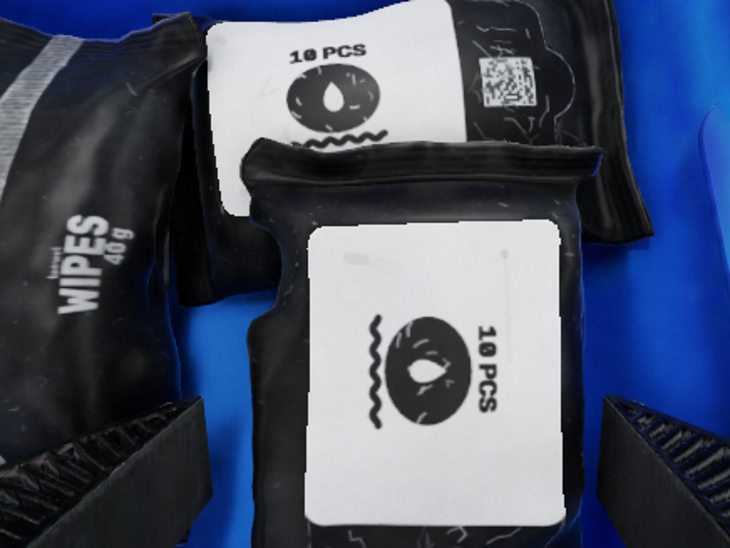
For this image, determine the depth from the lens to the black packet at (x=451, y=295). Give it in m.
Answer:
About 0.102 m
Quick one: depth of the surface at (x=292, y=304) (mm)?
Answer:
About 112 mm
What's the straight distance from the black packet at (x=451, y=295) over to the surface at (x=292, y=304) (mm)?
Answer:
About 36 mm
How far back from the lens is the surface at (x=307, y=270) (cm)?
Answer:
About 11.0 cm
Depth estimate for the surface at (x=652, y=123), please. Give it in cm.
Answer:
About 11.5 cm
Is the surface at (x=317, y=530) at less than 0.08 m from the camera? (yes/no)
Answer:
No
